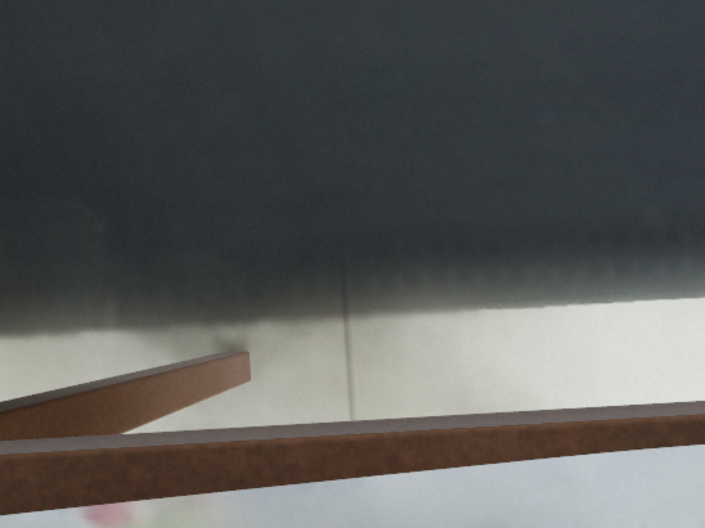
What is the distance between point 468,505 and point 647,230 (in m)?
0.799

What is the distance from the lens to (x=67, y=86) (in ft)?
3.144

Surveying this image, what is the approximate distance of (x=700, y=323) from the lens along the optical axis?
2.833ft

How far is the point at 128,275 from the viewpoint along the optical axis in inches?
36.99

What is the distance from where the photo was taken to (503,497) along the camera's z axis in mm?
148

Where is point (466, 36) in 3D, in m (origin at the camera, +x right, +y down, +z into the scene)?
(0.133, -0.259, 0.911)

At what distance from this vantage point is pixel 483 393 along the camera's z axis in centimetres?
88.7

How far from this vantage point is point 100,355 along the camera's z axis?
3.079 feet

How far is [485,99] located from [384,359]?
32.2cm

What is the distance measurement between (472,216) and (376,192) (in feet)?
0.378

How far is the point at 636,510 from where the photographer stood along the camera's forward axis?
5.75 inches

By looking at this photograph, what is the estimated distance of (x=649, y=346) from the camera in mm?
868

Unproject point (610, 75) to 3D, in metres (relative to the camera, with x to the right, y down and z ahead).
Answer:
(0.298, -0.217, 0.890)

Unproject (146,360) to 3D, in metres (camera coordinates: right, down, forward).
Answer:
(-0.239, 0.115, 0.932)

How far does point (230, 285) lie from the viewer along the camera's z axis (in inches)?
36.45

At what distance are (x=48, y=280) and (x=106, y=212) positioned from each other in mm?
105
